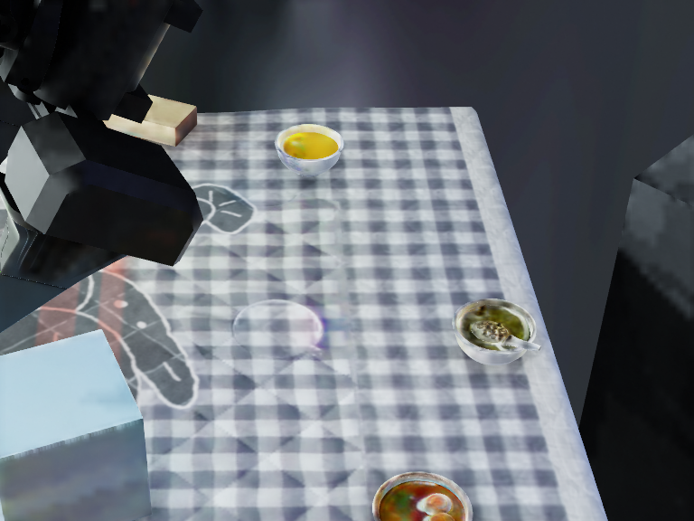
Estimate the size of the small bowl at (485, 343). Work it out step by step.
Physical span: about 4.1 cm
Opposite edges: (458, 342), (533, 317)
Span in the image = sqrt((533 - 458)^2 + (342 - 317)^2) = 79 px
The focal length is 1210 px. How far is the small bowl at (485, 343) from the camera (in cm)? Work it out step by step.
Distance = focal length * physical span / span in the image = 1210 * 4.1 / 79 = 62.8 cm
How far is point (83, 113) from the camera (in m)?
0.45
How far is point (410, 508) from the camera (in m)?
0.51
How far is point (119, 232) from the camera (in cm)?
40.9
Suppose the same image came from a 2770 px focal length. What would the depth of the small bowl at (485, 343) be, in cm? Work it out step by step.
Distance = focal length * physical span / span in the image = 2770 * 4.1 / 79 = 143.8 cm
